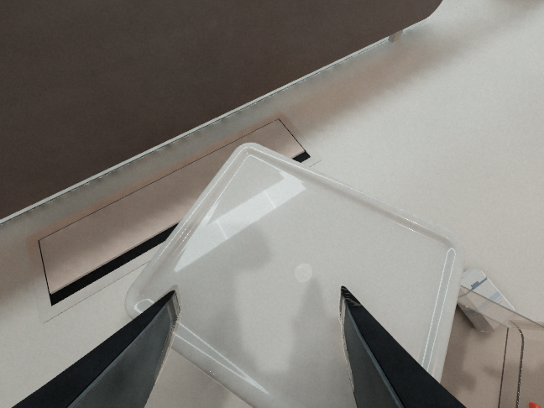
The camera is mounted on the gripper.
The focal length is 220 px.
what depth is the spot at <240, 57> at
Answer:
0.291 m
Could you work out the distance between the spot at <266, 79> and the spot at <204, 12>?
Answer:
0.127 m
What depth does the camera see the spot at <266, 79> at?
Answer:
0.341 m
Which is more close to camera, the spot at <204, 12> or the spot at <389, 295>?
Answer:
the spot at <389, 295>
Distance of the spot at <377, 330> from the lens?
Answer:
0.072 m
